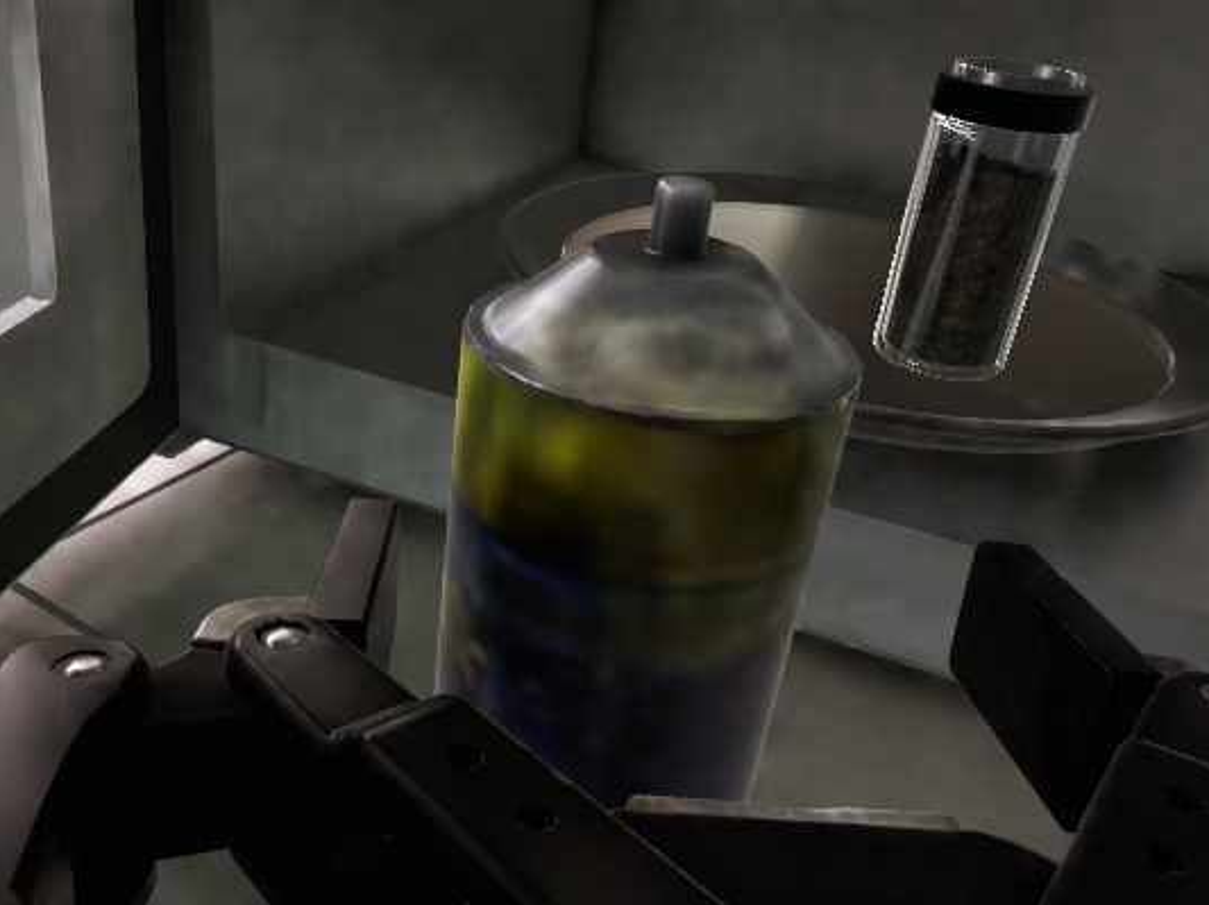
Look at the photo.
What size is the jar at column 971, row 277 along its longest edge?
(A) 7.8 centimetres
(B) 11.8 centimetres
A
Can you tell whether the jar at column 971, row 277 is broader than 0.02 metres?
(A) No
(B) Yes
B
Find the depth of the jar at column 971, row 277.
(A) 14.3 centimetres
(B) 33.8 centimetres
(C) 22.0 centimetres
B
